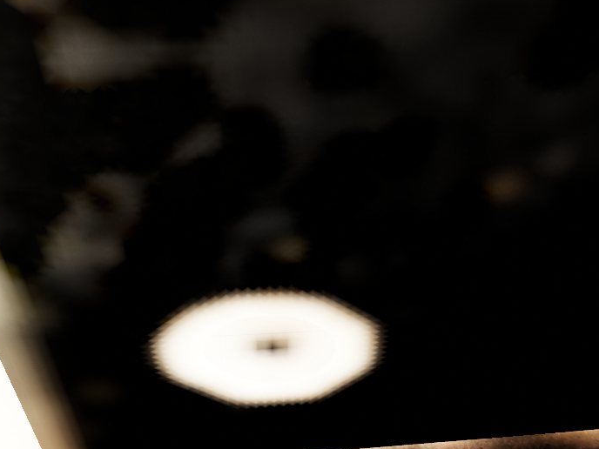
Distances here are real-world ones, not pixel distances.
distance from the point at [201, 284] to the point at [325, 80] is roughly 1.9ft
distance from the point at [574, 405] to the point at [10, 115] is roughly 5.9ft
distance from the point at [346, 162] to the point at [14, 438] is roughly 3.8ft
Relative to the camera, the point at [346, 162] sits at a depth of 4.2ft.
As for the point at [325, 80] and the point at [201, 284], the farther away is the point at [201, 284].
